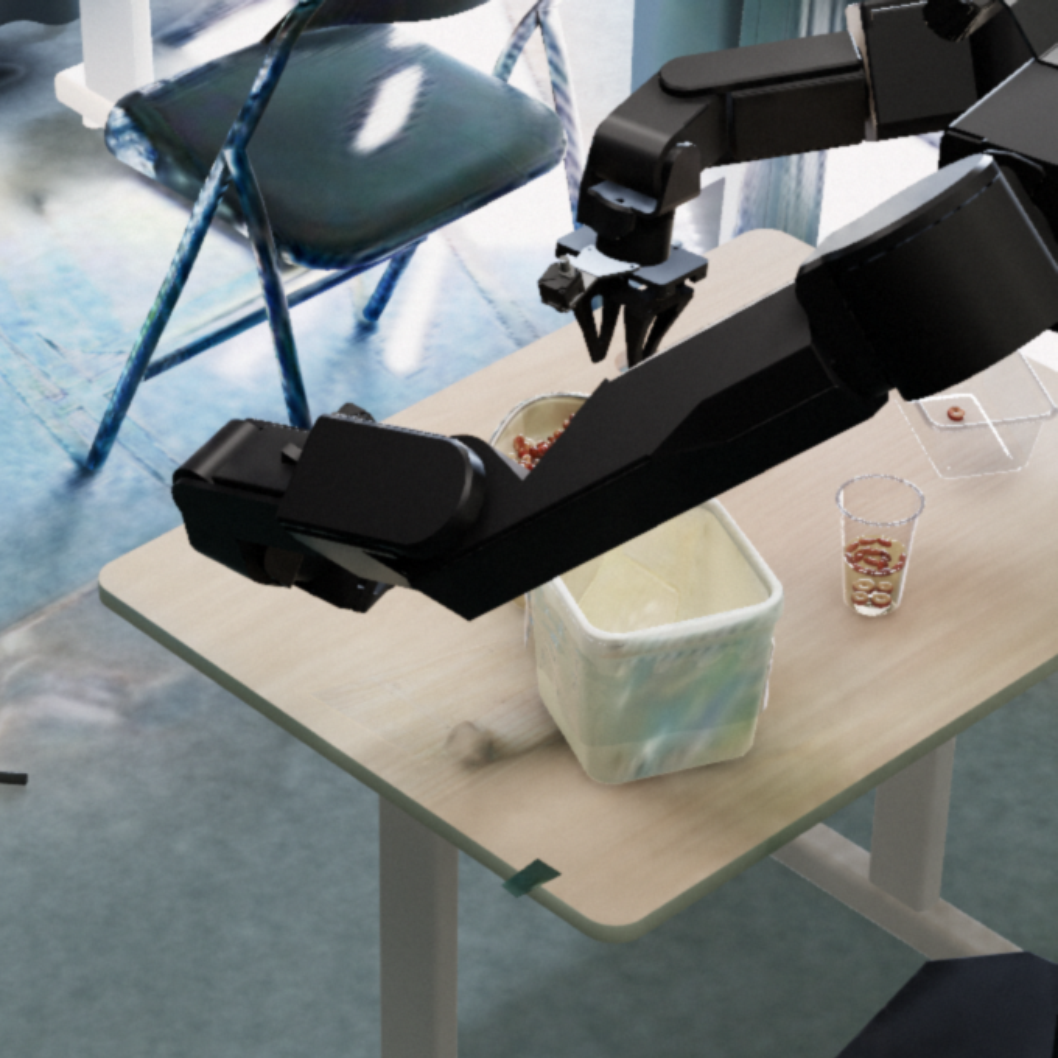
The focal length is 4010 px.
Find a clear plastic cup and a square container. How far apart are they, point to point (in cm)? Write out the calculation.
Clear plastic cup: at (887, 525), depth ≈ 309.9 cm
Square container: at (644, 693), depth ≈ 294.7 cm
Gap in the image plane ≈ 23.8 cm
Depth gap = 309.9 - 294.7 = 15.2 cm
Straight-line distance = √(gap in the image plane² + depth gap²) = √(23.8² + 15.2²) = 28.2 cm
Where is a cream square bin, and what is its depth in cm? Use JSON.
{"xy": [620, 658], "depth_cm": 292.0}
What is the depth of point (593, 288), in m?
3.04
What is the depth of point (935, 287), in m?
2.37
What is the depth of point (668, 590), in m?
3.09
